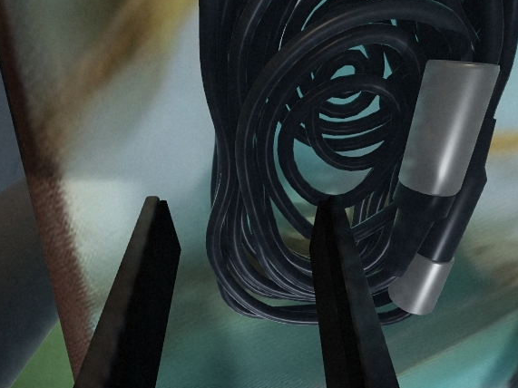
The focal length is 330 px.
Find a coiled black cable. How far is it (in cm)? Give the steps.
Location: (429, 208)
Edges: (214, 142), (490, 142)
Span in the image = 490 − 214 = 276 px
True span ≈ 9.0 cm
Distance from the camera = focal length × true span / span in the image = 330 × 9.0 / 276 = 10.8 cm
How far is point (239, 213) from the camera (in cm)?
13.4
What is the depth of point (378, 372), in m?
0.07
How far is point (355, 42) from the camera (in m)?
0.10
